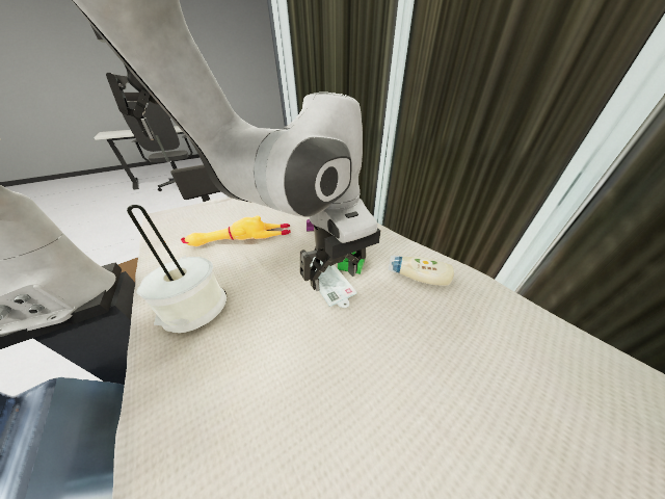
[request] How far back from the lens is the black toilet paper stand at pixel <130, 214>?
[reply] 31.7 cm
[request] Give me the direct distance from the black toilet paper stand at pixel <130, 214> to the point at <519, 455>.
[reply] 64.3 cm
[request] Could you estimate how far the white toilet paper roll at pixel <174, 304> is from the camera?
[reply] 37.3 cm
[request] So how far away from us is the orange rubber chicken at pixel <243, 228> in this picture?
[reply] 64.8 cm
